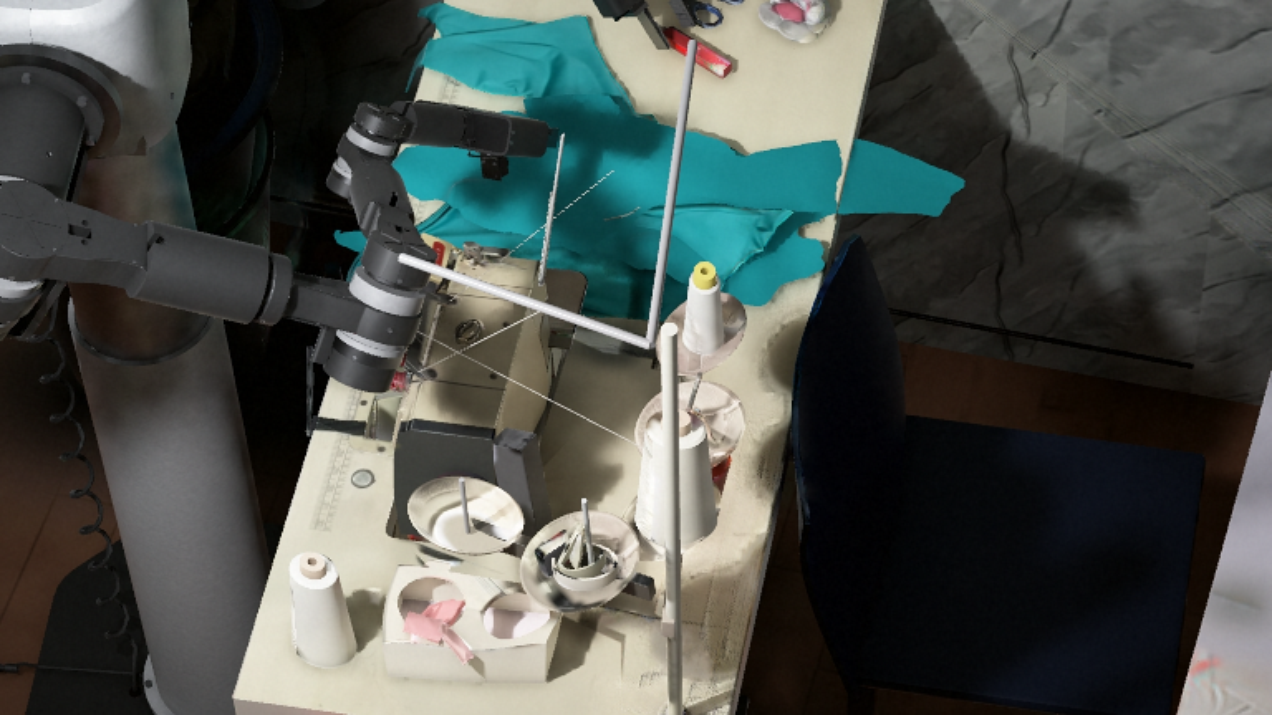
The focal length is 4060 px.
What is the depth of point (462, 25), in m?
5.115
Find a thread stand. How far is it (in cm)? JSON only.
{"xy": [472, 502], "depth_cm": 437.6}
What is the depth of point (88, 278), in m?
4.092
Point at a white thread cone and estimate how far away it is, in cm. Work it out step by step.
Position in the image: (312, 606)
Edge pixels: (291, 611), (347, 609)
Size in the image = sqrt((347 - 291)**2 + (611 - 609)**2) = 56 px
True size ~ 6.2 cm
Depth = focal length * true size / size in the image = 4060 * 6.2 / 56 = 449.5 cm
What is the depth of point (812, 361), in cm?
472.9
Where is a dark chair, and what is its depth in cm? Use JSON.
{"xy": [1079, 590], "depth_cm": 496.1}
